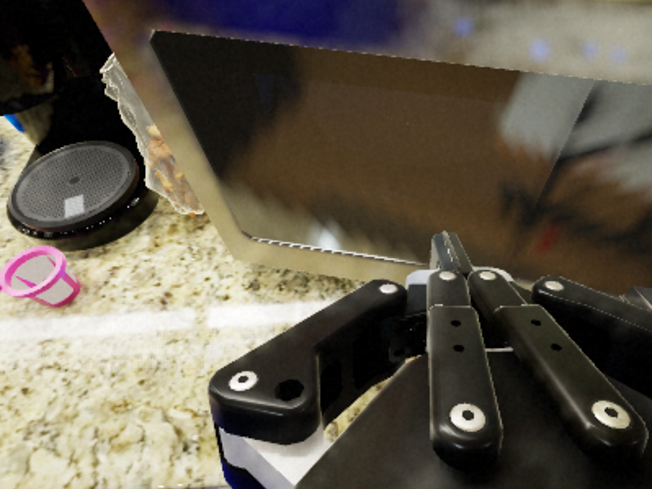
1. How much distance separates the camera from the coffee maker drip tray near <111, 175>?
About 0.475 meters from the camera.
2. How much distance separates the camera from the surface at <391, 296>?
About 0.112 meters from the camera.
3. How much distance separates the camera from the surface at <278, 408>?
About 0.080 meters from the camera.
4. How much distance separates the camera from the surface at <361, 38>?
About 0.183 meters from the camera.
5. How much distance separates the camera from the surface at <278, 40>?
About 0.198 meters from the camera.
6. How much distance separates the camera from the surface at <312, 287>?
About 0.414 meters from the camera.
